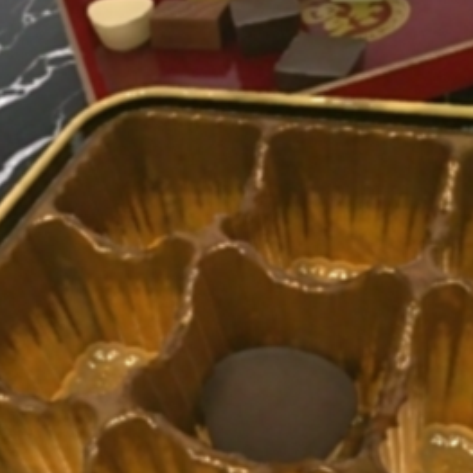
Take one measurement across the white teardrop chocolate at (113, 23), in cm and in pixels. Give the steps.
Actual size ≈ 2.6 cm
Endpoints: (91, 23), (148, 23)
Apparent size = 148 - 91 = 57 px
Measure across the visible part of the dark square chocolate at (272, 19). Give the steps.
Actual size ≈ 2.7 cm
Endpoints: (235, 28), (301, 14)
Apparent size = sqrt((301 - 235)^2 + (28 - 14)^2) = 67 px
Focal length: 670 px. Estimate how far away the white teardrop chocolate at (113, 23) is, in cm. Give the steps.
Distance from the camera = focal length * actual size / apparent size = 670 * 2.6 / 57 = 30.6 cm
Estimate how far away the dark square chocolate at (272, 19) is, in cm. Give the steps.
Distance from the camera = focal length * actual size / apparent size = 670 * 2.7 / 67 = 27.0 cm
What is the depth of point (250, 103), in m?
0.17
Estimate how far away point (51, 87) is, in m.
0.31
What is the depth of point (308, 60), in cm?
24.7
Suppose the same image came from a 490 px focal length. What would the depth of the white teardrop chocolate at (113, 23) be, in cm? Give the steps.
Distance from the camera = focal length * actual size / apparent size = 490 * 2.6 / 57 = 22.4 cm
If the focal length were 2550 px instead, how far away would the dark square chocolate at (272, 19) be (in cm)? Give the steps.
Distance from the camera = focal length * actual size / apparent size = 2550 * 2.7 / 67 = 102.8 cm
